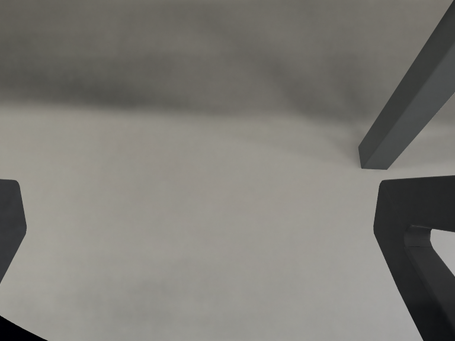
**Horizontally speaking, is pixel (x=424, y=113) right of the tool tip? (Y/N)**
Y

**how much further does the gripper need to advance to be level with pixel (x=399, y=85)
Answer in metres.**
about 0.373 metres

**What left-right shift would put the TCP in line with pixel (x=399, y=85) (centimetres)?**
22.6 centimetres right

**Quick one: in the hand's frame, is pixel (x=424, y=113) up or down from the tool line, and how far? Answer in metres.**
0.034 metres down

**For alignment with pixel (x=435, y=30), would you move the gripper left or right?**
right

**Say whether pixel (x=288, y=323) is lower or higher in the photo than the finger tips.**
lower

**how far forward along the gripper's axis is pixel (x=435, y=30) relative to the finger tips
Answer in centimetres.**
about 31.4 centimetres

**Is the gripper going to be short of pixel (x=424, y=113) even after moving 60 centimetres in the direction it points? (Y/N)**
N

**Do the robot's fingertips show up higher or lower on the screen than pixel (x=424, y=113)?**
lower

